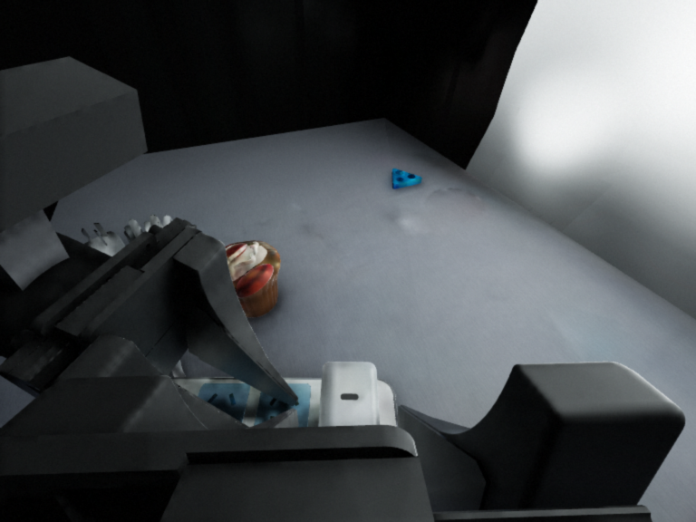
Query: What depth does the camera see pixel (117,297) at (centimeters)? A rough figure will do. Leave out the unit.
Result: 10
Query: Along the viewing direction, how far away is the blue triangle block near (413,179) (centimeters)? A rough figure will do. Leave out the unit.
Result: 46
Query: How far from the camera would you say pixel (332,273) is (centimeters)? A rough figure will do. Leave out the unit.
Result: 33
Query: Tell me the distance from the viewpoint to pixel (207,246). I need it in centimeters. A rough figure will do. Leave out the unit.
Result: 13
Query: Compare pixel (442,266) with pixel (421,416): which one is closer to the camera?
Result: pixel (421,416)
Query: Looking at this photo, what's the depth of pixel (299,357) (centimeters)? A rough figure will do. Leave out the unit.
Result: 25
